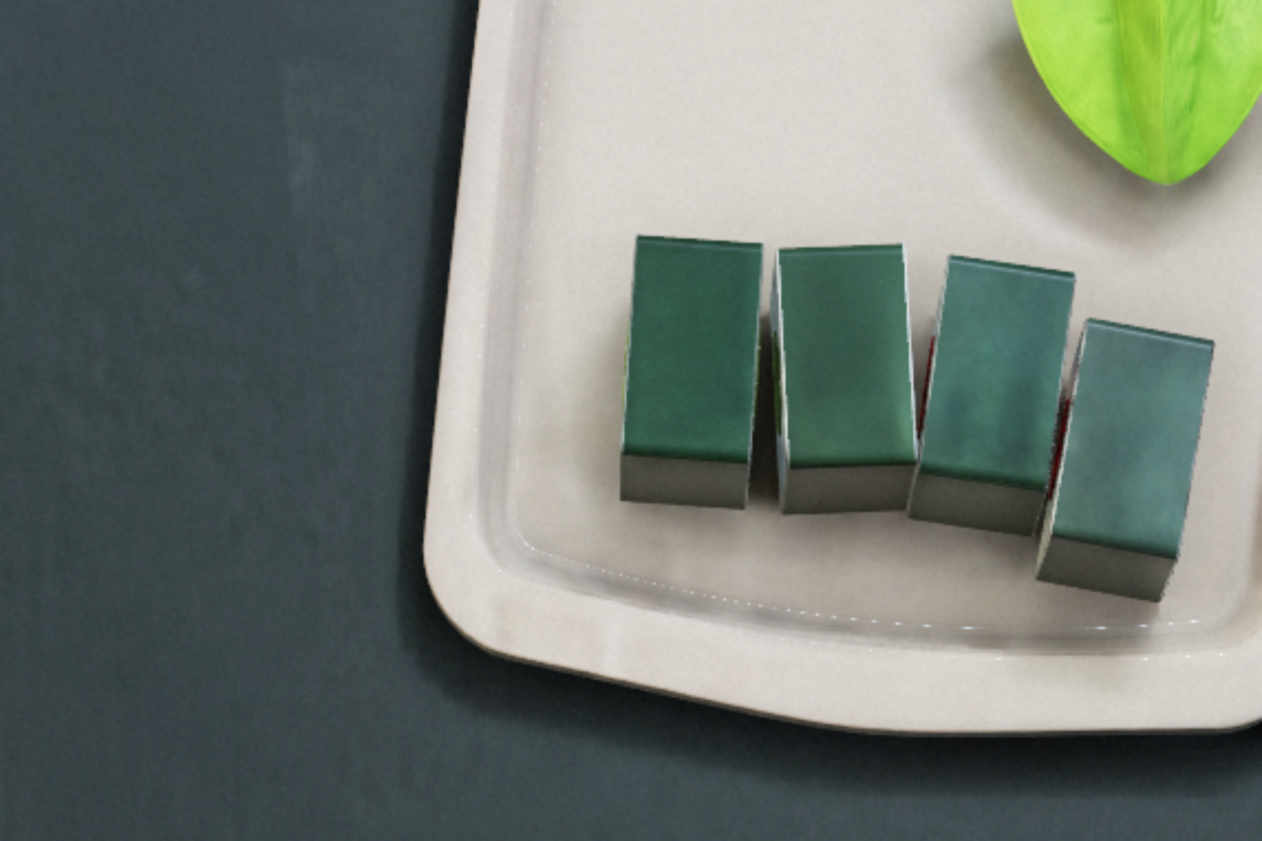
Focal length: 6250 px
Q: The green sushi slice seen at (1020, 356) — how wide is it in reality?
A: For the green sushi slice seen at (1020, 356), the width is 2.2 centimetres.
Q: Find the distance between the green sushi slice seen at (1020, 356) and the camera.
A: From the lens, the green sushi slice seen at (1020, 356) is about 101.2 centimetres away.
